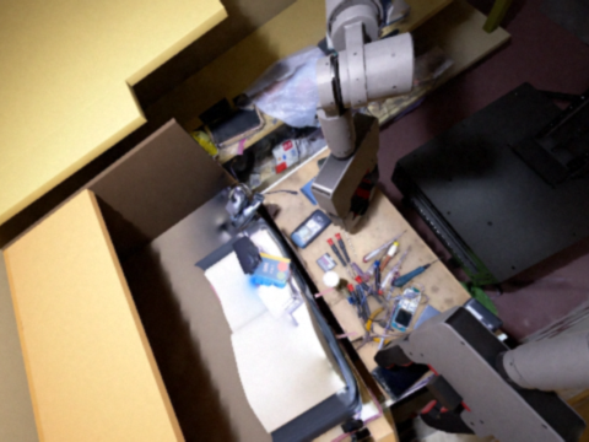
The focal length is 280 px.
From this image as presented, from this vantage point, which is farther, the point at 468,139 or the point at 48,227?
the point at 468,139

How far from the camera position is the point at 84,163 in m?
0.467

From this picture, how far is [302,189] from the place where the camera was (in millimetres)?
833

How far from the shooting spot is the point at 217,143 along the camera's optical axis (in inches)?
39.07

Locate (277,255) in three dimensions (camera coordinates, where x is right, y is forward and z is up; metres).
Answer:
(-0.040, 0.620, -0.077)

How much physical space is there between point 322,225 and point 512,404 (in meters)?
0.499

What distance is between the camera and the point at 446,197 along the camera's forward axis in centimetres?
102.7

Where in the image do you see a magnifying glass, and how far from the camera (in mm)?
(373,311), 698 mm

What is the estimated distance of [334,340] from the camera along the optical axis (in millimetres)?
550

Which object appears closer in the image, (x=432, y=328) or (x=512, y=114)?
(x=432, y=328)

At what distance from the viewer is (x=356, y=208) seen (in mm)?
776

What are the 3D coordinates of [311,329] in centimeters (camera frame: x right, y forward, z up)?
(2.9, 54.7, -20.9)

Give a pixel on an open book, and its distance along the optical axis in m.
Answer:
[302, 400], 0.525 m

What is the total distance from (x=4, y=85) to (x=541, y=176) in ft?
4.880

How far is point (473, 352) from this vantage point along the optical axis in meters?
0.388

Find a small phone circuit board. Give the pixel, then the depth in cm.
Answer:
[406,313], 69.3 cm

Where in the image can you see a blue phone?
[302, 238]

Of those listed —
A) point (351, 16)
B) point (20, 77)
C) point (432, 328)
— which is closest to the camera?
point (351, 16)

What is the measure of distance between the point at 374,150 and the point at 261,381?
1.668 ft

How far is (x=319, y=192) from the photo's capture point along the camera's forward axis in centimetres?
51.0

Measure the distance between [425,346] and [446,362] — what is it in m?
0.033
